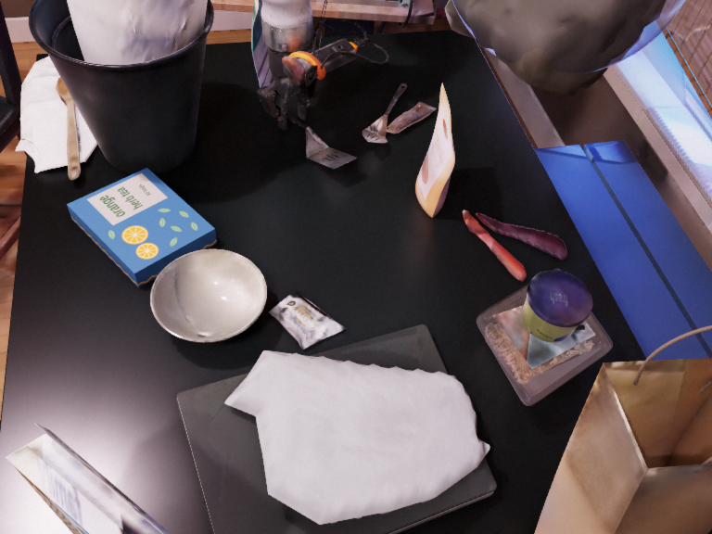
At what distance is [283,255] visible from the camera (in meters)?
1.152

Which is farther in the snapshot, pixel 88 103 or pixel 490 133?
pixel 490 133

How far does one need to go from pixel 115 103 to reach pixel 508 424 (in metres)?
0.766

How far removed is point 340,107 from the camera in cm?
140.1

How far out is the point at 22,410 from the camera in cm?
94.9

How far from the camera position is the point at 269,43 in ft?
3.911

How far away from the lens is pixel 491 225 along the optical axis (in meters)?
1.223

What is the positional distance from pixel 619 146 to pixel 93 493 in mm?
1664

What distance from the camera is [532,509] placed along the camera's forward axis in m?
0.919

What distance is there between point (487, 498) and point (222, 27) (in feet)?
7.779

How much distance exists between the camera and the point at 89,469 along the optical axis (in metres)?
0.589

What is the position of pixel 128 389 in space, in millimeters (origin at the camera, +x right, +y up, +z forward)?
(-323, -174, 980)

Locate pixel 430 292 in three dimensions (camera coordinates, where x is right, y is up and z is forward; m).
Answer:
(0.122, -0.042, 1.129)

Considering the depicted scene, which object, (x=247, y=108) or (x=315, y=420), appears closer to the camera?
(x=315, y=420)

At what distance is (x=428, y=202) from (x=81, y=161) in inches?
24.52

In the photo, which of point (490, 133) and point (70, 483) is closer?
point (70, 483)

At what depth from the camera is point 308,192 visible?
1.247m
